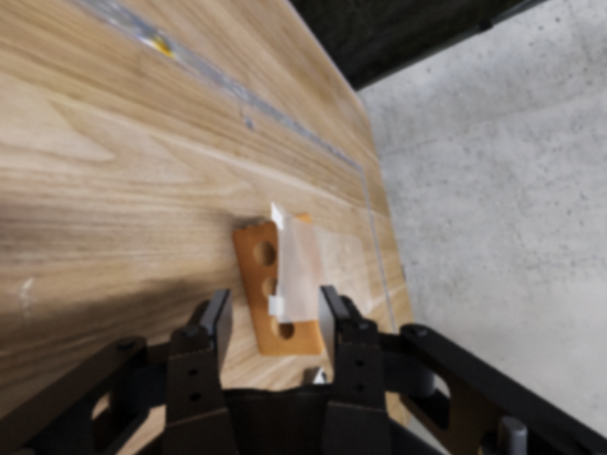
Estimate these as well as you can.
how far point (234, 202) from gripper fingers
13.3 centimeters
After going 3 centimeters forward, am I still short of point (105, 70)? Yes or no?
Yes
At what distance from the camera does point (219, 213) appear?
24.5 centimeters
Horizontal alignment with point (105, 70) requires moving which way, left or right?
Left
For a straight-on approach to point (219, 213), what lateral and vertical repositioning does the gripper need first?
4.3 centimeters left / 3.2 centimeters up
